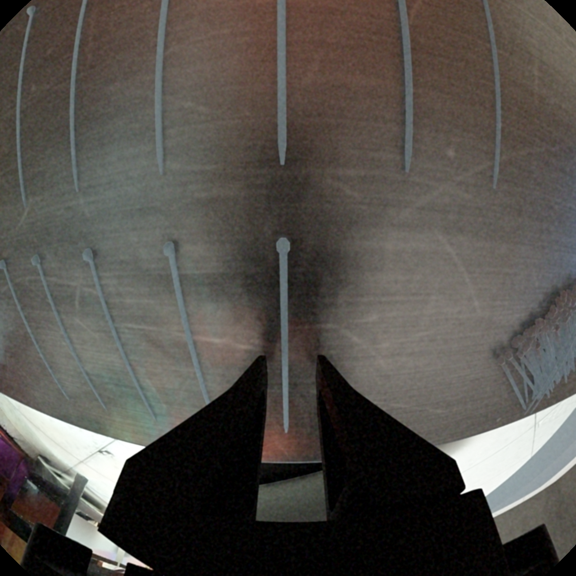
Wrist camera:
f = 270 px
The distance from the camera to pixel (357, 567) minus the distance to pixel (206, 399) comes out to -0.10 m.
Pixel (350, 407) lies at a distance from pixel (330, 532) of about 0.04 m.
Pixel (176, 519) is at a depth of 0.03 m.
